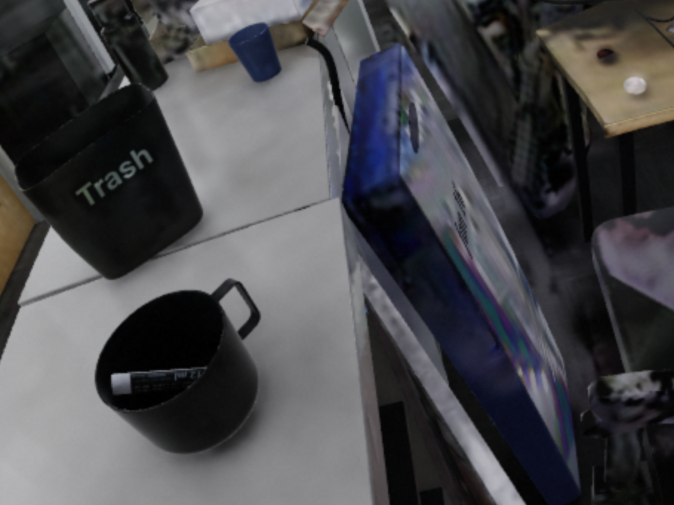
whats closer to the camera the black trash bin near <101, 162> or the large blue box near <411, 190>
the black trash bin

check: width of the black trash bin near <101, 162> < 0.3 metres? Reply YES or NO.
YES

